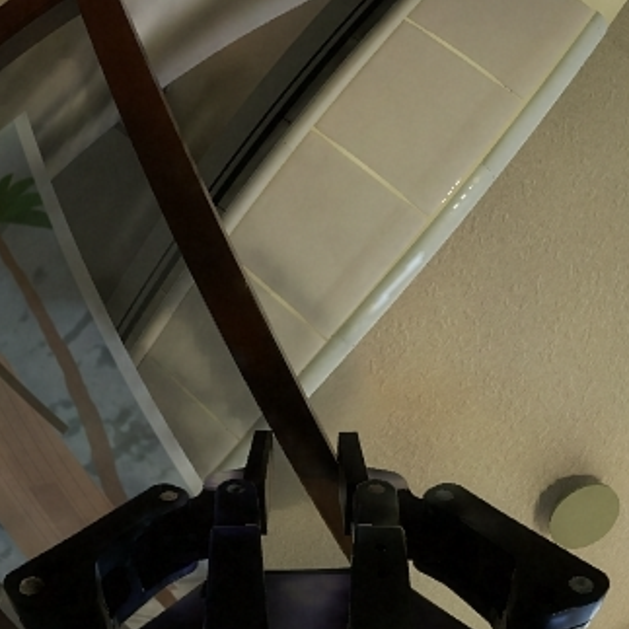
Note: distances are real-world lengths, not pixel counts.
Straight-line distance, the spot at (322, 32) to the spot at (295, 448): 15.2 inches.
The distance between the lens and the spot at (544, 92) is 9.7 inches.
The spot at (544, 92) and the spot at (250, 339) sit about 10.2 inches from each other.
A straight line from the spot at (178, 242) to the spot at (221, 78) would be 13.3 inches long.
